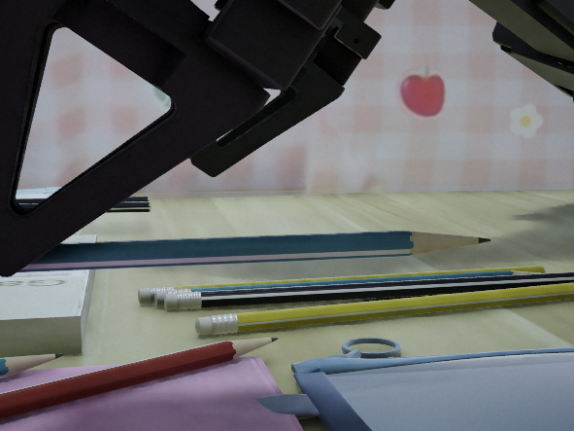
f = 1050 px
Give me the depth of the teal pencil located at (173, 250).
about 26.4 cm

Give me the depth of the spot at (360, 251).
about 27.1 cm

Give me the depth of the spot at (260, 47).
about 21.8 cm

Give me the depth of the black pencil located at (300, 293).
about 45.0 cm

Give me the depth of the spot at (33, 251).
about 25.4 cm

